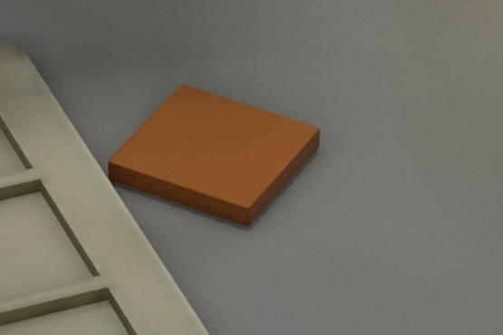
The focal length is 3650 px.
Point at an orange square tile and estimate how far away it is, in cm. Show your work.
Position in the image: (227, 148)
Endpoints: (138, 129), (290, 179)
Size in the image = √((290 − 138)² + (179 − 129)²) = 160 px
Real size ≈ 2.6 cm
Distance from the camera = focal length × real size ÷ size in the image = 3650 × 2.6 ÷ 160 = 59.3 cm
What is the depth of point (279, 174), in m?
0.571
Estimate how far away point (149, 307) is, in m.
0.541
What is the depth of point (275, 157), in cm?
57.4
